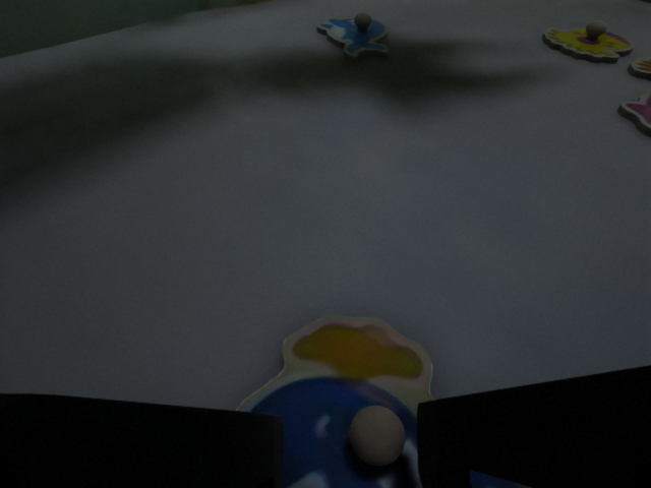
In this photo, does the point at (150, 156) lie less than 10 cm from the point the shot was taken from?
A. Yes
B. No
B
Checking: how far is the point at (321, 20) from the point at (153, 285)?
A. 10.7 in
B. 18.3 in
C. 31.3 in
A
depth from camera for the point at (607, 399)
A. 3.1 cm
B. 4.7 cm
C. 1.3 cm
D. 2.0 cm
A
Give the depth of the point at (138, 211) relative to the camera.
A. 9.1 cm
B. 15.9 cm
B
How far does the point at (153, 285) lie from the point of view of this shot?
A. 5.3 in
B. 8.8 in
A
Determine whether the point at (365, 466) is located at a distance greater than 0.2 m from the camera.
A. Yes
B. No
B
